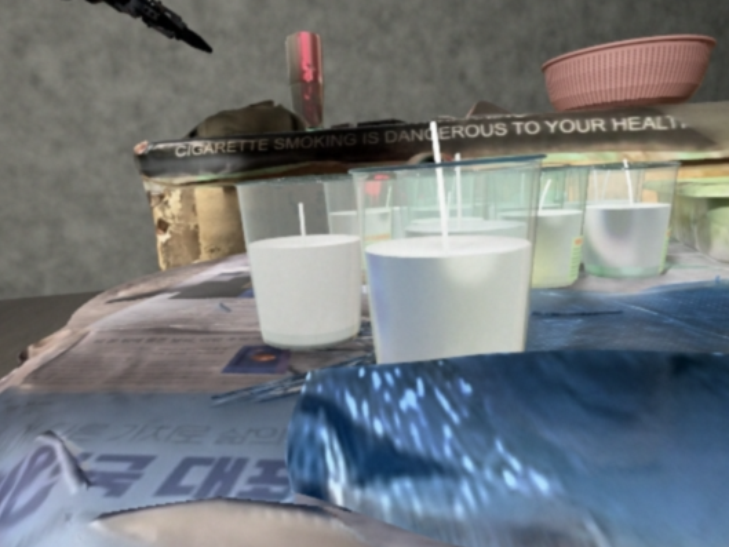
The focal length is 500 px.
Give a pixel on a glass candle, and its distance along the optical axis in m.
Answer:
(316, 240), 0.234 m

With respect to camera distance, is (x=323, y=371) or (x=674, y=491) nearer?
(x=674, y=491)

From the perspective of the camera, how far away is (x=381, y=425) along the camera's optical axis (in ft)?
0.427

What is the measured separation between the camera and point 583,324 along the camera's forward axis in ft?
0.877

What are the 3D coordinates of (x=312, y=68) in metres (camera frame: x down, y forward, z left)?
(-0.397, 0.966, 0.102)

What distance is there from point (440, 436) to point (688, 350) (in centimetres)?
14.8

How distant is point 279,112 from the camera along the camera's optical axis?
96.3cm

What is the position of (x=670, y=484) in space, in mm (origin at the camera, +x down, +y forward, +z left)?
(40, 99, -58)

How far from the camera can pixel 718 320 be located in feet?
0.837

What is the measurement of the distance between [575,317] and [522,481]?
19.3cm

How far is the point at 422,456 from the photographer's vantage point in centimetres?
12.0

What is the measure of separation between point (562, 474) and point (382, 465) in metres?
0.041

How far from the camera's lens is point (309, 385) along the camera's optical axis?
0.488 feet

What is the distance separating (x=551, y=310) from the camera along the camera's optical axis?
297mm

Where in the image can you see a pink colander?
(578, 88)

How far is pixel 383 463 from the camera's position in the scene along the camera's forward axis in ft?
0.402

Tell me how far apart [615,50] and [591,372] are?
0.870 m

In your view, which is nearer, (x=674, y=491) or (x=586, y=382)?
(x=674, y=491)

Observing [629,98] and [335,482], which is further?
[629,98]
